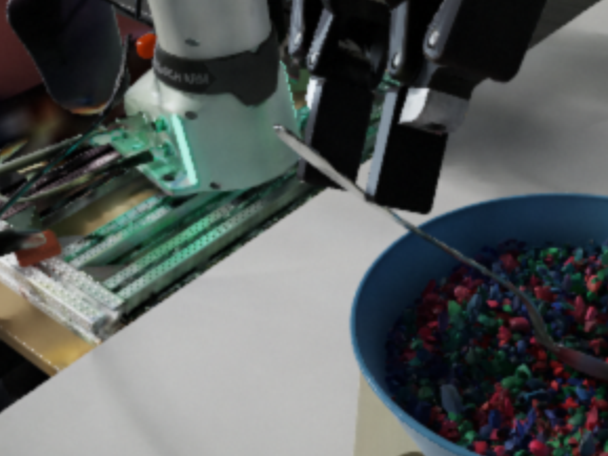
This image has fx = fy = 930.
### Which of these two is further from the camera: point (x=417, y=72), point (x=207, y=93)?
point (x=207, y=93)

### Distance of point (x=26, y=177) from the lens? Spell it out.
one thousand fifty-eight millimetres

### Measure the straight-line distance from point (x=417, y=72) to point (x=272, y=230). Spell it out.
four hundred ninety-one millimetres

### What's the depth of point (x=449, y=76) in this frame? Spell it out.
two hundred seventy-four millimetres

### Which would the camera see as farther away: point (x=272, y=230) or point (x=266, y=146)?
point (x=266, y=146)

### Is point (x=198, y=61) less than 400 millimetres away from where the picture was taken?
no

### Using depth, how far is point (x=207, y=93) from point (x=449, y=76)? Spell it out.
six hundred fifty millimetres

